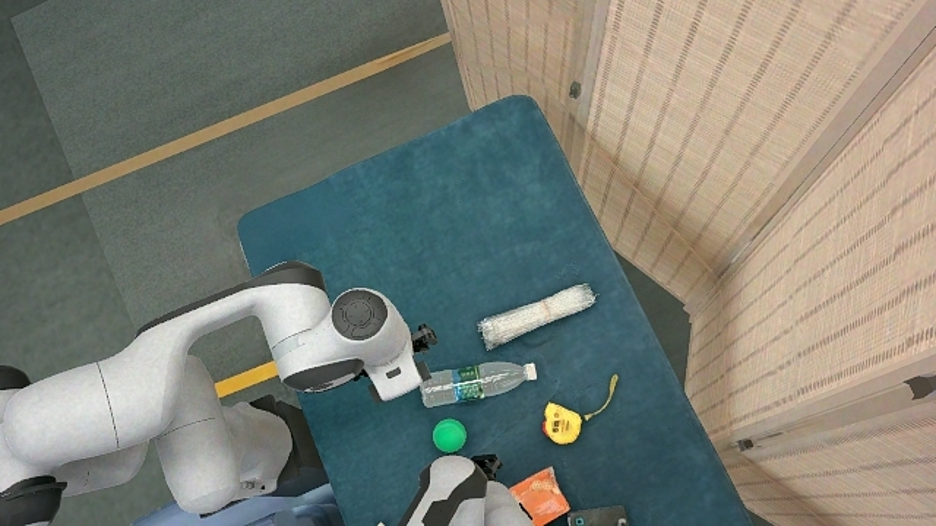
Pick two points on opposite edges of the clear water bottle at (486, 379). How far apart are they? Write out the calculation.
Physical size ≈ 20.8 cm
Edge pixels: (421, 391), (527, 372)
Apparent size = √((527 − 421)² + (391 − 372)²) = 108 px
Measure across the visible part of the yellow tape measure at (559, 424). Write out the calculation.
Physical size ≈ 6.6 cm
Edge pixels: (547, 419), (579, 433)
Apparent size = √((579 − 547)² + (433 − 419)²) = 35 px
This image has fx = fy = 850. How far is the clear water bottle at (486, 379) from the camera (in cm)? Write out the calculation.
Distance = focal length × physical size / apparent size = 850 × 20.8 / 108 = 163.7 cm
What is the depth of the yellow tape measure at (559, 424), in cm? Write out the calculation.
Distance = focal length × physical size / apparent size = 850 × 6.6 / 35 = 160.3 cm
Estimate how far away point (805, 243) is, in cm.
137.4
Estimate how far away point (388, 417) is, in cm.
167.7
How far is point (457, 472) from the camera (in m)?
1.208
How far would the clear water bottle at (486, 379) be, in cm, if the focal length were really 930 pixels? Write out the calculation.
Distance = focal length × physical size / apparent size = 930 × 20.8 / 108 = 179.1 cm
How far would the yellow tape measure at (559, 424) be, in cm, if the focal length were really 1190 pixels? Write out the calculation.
Distance = focal length × physical size / apparent size = 1190 × 6.6 / 35 = 224.4 cm
